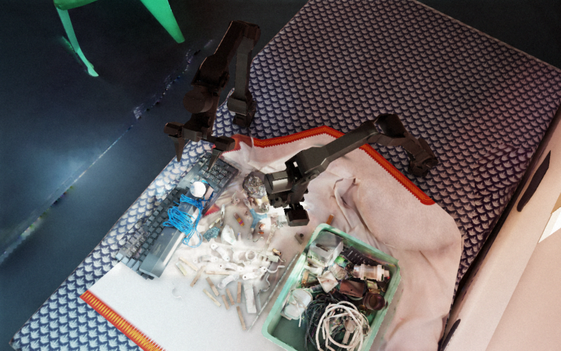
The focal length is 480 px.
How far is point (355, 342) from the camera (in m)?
1.317
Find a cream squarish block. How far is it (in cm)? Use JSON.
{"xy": [328, 281], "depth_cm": 141.5}
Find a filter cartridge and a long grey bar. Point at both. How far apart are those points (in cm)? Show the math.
Filter cartridge: at (360, 272), depth ~ 139.2 cm
Long grey bar: at (154, 268), depth ~ 138.4 cm
Gap in the image plane ~ 59.7 cm
Depth gap = 139.2 - 138.4 = 0.8 cm
Straight-line distance = sqrt(gap in the image plane**2 + depth gap**2) = sqrt(59.7**2 + 0.8**2) = 59.7 cm
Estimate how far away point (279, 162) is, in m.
1.578
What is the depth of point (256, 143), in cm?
167.1
